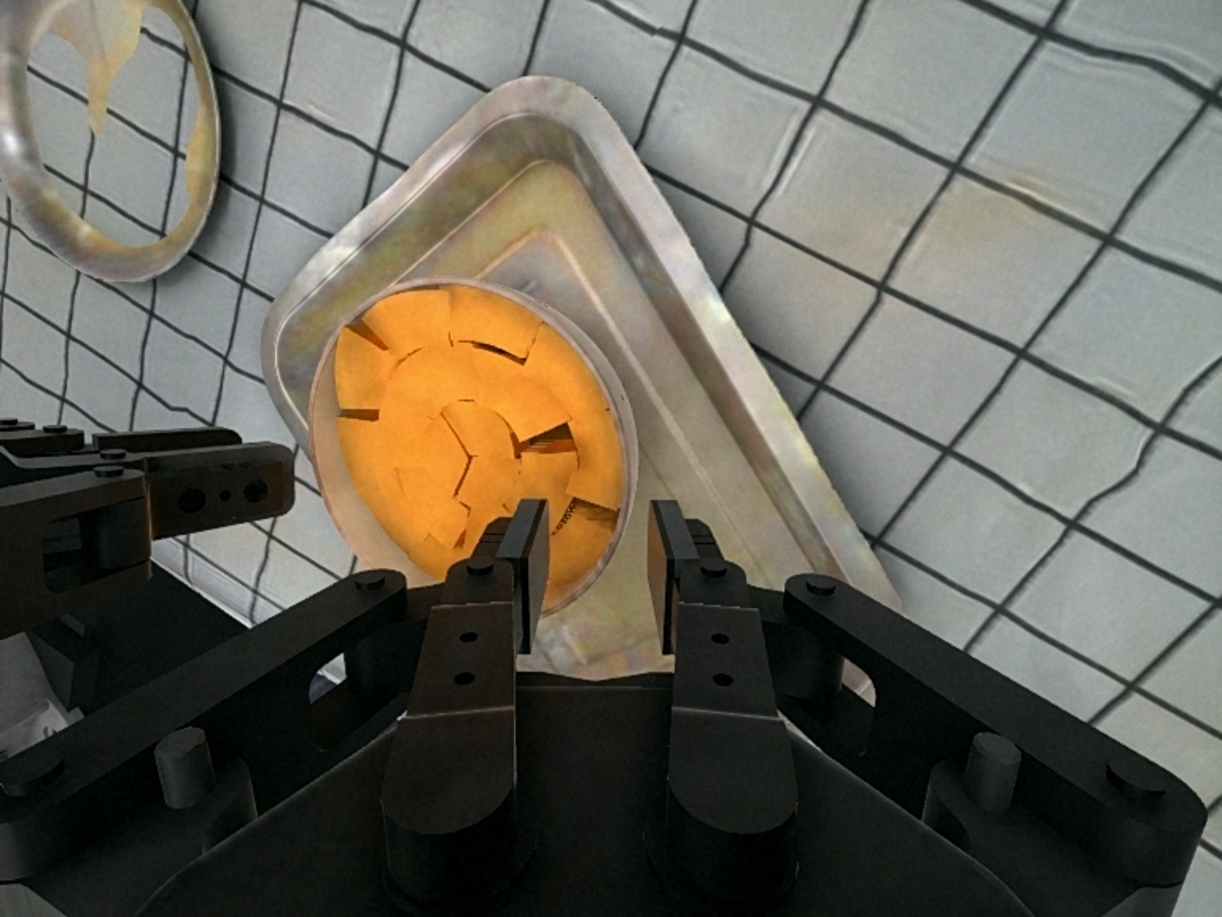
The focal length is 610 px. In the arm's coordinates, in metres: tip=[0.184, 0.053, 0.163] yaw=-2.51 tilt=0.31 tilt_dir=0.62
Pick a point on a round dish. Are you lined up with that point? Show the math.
Round dish: pixel (118, 19)
Going straight down, the gripper lands at: (670, 454)
Offset right in the picture ≈ -0.245 m
Offset up in the picture ≈ 0.167 m
Picture right, in the arm's axes = (cos(yaw), sin(yaw)) = (cos(-2.51), sin(-2.51)) = (-0.807, -0.590)
Picture up, in the arm's axes = (-sin(yaw), cos(yaw)) = (0.590, -0.807)
Move = offset right * picture right + offset up * picture up = -0.245 * (-0.807, -0.590) + 0.167 * (0.590, -0.807) = (0.296, 0.010) m
Goal = tip + move = (0.184, 0.053) + (0.296, 0.010) = (0.480, 0.063) m
Length of the move = sqrt(0.296^2 + 0.010^2) = 0.296 m
Lined up (within 0.02 m)? 0.296 >= 0.02, so no
